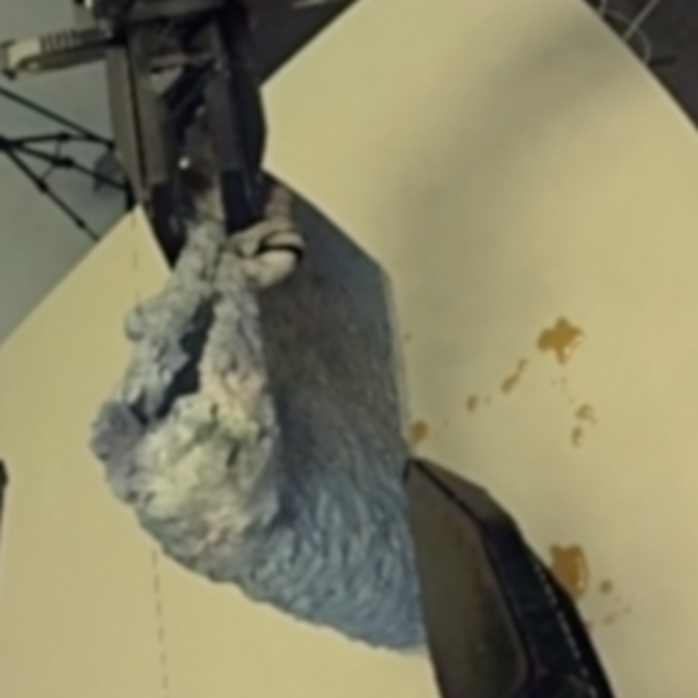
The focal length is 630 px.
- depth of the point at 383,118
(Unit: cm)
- 57.5 cm
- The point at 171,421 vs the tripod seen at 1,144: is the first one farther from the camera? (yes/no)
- no
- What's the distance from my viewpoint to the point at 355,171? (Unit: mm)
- 580 mm
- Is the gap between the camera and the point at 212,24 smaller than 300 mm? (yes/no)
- yes
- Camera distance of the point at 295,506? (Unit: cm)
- 12.6 cm
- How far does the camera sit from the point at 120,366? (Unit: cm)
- 74.4 cm
